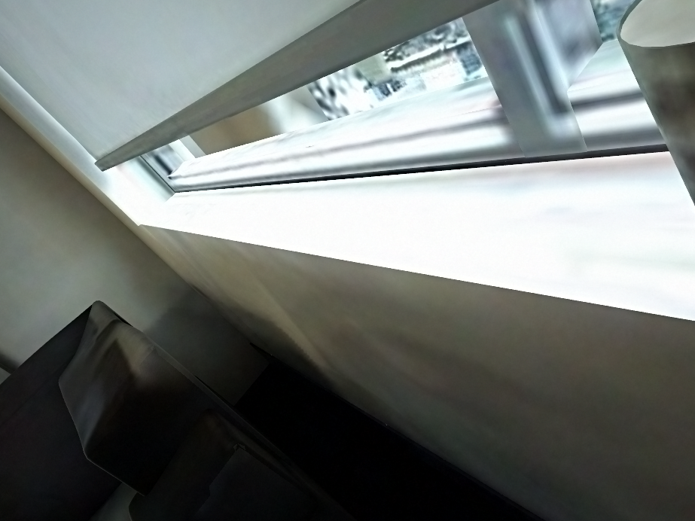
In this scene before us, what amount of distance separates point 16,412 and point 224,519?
2.483 ft

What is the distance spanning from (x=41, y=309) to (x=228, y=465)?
1.112m

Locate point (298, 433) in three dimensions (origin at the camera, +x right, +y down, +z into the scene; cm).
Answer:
(-17.7, 62.7, 164.3)

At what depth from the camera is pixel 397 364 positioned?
0.696 meters

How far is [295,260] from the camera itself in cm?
62.9

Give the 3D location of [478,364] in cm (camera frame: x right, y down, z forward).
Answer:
(14.1, 11.2, 48.3)

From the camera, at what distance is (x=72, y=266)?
1596mm

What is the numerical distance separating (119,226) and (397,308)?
1471 millimetres

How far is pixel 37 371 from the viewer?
1307mm

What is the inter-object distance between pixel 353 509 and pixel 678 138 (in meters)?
1.361

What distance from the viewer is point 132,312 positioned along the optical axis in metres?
1.721

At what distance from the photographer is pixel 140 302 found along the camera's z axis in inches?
68.28

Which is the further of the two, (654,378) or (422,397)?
(422,397)

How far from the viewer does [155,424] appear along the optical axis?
916mm

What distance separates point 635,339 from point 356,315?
39.7 centimetres

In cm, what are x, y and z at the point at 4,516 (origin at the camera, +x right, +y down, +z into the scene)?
(-90.6, 67.7, 121.8)

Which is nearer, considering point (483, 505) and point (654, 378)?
point (654, 378)

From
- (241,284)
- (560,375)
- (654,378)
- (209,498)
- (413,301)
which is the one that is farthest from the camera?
(241,284)

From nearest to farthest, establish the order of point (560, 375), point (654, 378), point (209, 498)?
1. point (654, 378)
2. point (560, 375)
3. point (209, 498)

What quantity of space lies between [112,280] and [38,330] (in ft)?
0.912

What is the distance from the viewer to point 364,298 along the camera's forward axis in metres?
0.562

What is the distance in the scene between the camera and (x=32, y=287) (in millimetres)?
1537

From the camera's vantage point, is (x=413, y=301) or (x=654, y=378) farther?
(x=413, y=301)
